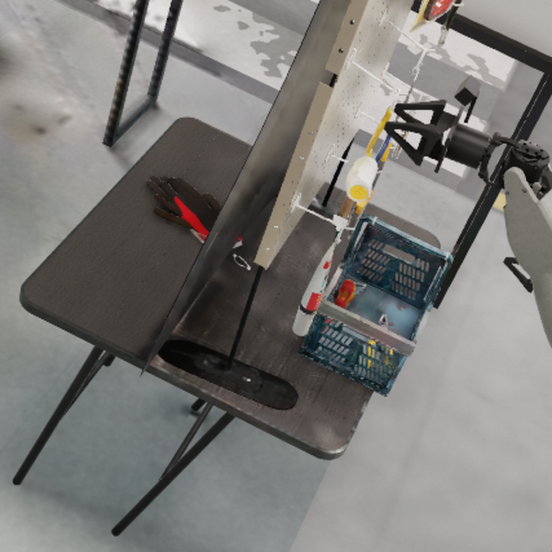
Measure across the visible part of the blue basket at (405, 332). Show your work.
Physical size: about 30.1 cm
Opposite edges: (342, 375), (410, 236)
Size in pixels = sqrt((410 - 342)^2 + (375 - 236)^2) = 155 px
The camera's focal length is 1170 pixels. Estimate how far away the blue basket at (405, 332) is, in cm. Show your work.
Distance from the camera = focal length * physical size / size in pixels = 1170 * 30.1 / 155 = 227.2 cm
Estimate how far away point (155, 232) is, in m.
2.405
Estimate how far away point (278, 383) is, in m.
2.201
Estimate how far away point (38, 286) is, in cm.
219.5
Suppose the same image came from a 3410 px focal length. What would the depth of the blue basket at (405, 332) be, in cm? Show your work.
Distance from the camera = focal length * physical size / size in pixels = 3410 * 30.1 / 155 = 662.2 cm
